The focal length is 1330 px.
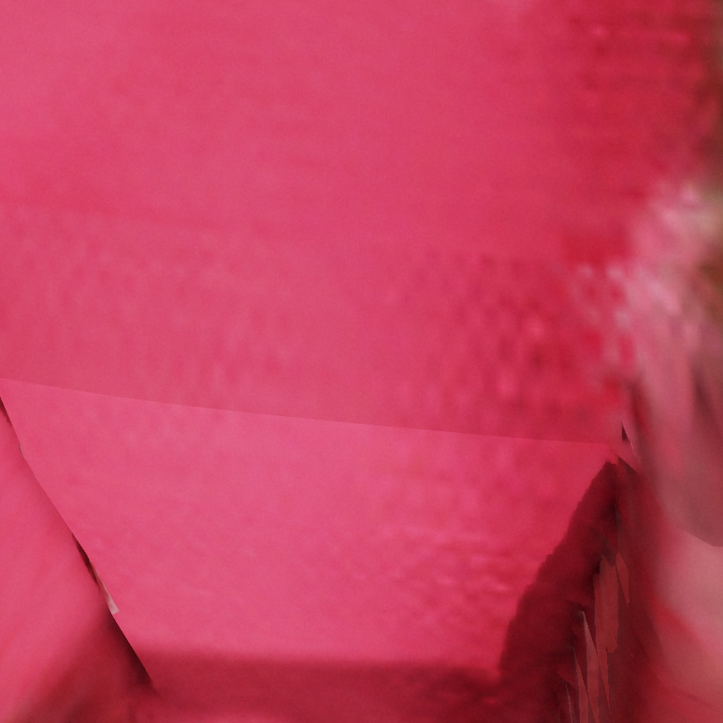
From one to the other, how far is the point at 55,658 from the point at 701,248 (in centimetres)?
5.6

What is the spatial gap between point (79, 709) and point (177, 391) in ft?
0.106

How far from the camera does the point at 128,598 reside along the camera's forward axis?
3.79 inches

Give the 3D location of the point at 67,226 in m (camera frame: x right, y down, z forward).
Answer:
(-0.019, -0.009, 0.085)

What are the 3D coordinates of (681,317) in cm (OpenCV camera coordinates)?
(1.9, -0.3, 8.0)

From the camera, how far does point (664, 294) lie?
3.17 inches

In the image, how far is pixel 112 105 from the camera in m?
0.086

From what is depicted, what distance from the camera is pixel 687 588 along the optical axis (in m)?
0.074

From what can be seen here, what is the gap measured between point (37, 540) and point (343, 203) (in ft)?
0.122

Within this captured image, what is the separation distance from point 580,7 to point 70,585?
5.7cm

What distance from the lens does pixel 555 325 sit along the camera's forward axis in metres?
0.080

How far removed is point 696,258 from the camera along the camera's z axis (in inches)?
3.20

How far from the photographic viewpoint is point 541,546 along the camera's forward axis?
84 mm

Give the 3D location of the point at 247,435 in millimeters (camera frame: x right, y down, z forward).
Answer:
(-7, 5, 83)

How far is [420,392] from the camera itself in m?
0.080

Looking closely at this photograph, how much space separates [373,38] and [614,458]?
31 millimetres

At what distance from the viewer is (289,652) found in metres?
0.096
